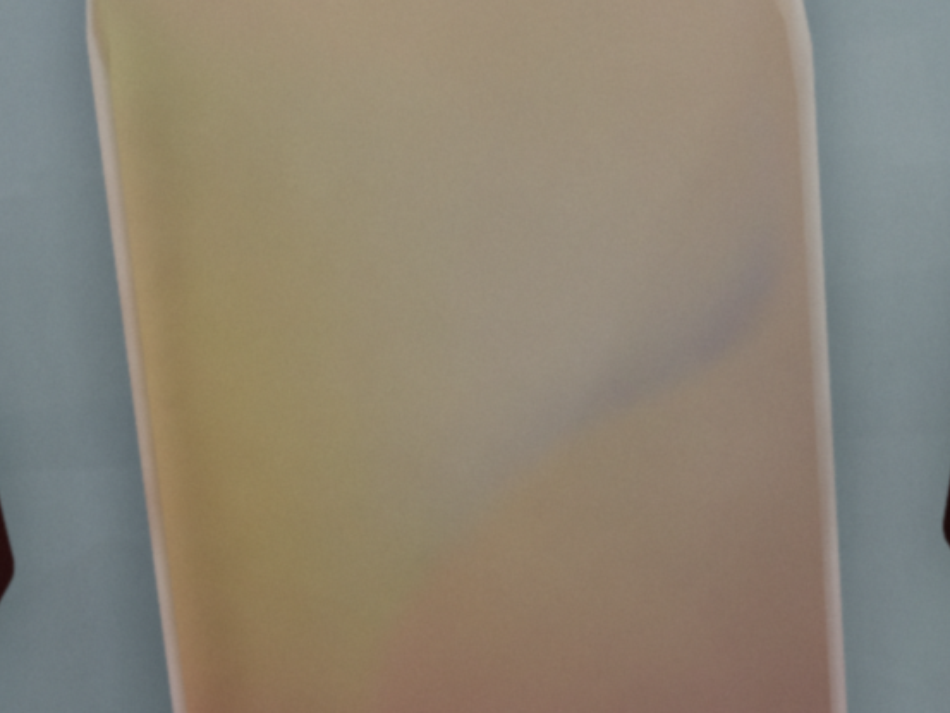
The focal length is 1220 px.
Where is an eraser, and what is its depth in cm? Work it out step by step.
Location: (493, 133)
Opposite edges: (140, 461), (831, 425)
Apparent span = √((831 − 140)² + (461 − 425)²) = 692 px
Physical span ≈ 3.9 cm
Distance = focal length × physical span ÷ apparent span = 1220 × 3.9 ÷ 692 = 6.9 cm
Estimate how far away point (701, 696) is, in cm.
7.5
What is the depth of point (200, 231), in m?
0.065
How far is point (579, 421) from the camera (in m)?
0.069
